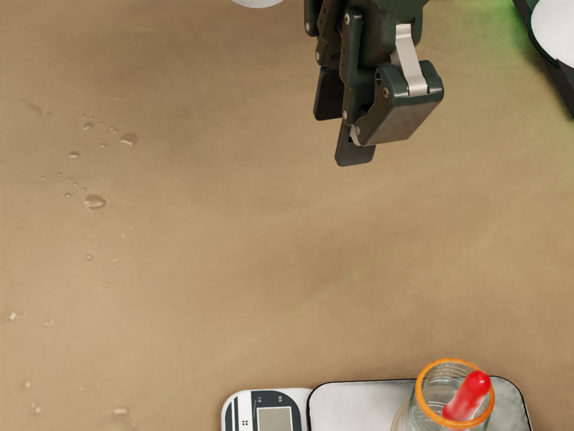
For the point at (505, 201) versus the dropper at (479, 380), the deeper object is the point at (505, 201).
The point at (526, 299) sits 73.1 centimetres from the camera.
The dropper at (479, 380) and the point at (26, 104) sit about 50.8 centimetres from each other.
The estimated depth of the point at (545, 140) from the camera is 84.5 centimetres.
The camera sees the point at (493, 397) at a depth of 52.2 centimetres.
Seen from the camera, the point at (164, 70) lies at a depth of 88.6 centimetres.
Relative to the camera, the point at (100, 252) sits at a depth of 74.5 centimetres.
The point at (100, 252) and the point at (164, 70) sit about 21.4 centimetres from each other.
